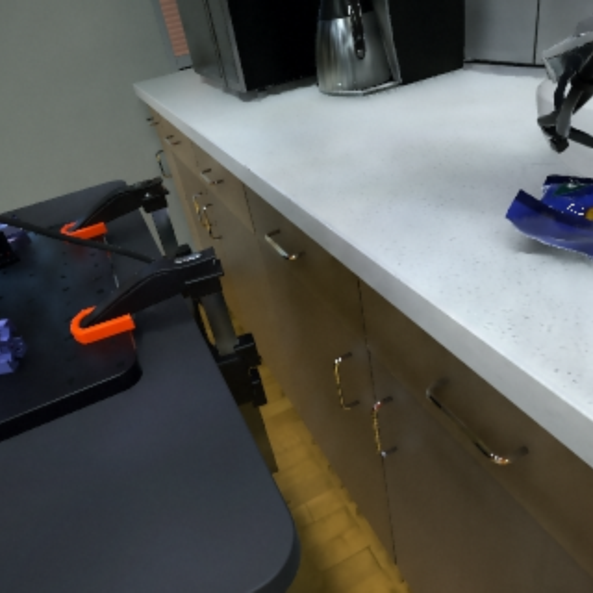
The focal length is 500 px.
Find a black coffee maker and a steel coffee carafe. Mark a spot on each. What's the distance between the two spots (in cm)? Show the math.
Black coffee maker: pixel (412, 39), depth ≈ 97.3 cm
Steel coffee carafe: pixel (354, 36), depth ≈ 91.3 cm
Offset in the image plane ≈ 12.1 cm
Depth offset = 97.3 − 91.3 = 6.0 cm
Total distance = √(offset in the image plane² + depth offset²) = √(12.1² + 6.0²) = 13.5 cm
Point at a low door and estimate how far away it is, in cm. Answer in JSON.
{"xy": [306, 330], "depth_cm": 92.9}
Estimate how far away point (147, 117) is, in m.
1.833
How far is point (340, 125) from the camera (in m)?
0.866
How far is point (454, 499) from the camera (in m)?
0.588
